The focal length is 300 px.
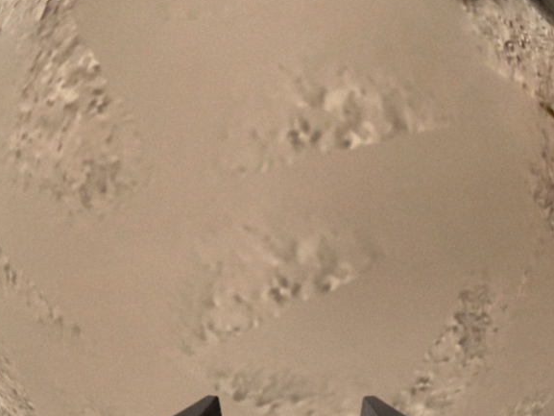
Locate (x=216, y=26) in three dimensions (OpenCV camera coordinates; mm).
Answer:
(-33, -95, 134)

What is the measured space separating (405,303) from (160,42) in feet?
0.637

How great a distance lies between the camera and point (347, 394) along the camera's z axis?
5.93 inches

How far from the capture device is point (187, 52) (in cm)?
13.5

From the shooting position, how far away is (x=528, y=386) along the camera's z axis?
0.155m

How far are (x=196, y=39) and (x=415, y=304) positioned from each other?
185 millimetres

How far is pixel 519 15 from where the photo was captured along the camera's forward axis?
131 millimetres

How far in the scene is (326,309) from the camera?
0.146 m

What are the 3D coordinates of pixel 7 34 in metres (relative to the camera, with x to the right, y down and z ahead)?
(-0.208, -0.130, 0.130)

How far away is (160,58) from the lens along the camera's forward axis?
13.5cm

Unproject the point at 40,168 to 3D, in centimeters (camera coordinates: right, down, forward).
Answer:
(-14.4, -2.4, 13.9)

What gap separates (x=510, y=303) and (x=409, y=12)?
196 millimetres

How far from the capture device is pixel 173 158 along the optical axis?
139mm

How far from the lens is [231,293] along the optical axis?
0.475 feet

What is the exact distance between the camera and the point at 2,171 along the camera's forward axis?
139 mm

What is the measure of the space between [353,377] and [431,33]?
0.206 m

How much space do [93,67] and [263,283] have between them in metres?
0.154

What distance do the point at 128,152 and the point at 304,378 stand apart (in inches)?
6.15
